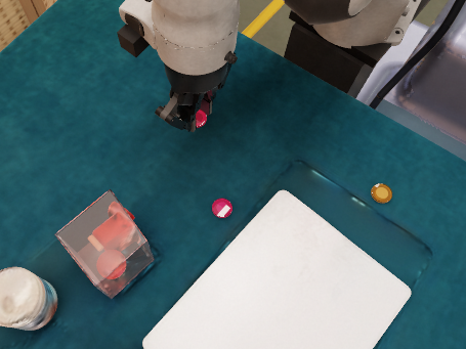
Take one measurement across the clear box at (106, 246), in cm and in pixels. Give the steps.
Actual span ≈ 8.1 cm
Edges: (80, 268), (135, 223)
Apparent span = √((135 - 80)² + (268 - 223)²) = 71 px
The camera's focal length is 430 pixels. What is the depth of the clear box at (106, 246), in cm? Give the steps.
Distance = focal length × actual span / apparent span = 430 × 8.1 / 71 = 49.1 cm
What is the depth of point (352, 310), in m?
0.567
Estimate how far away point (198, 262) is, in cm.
60.3
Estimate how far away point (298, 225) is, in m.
0.614
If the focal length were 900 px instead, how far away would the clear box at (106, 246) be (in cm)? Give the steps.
Distance = focal length × actual span / apparent span = 900 × 8.1 / 71 = 102.7 cm
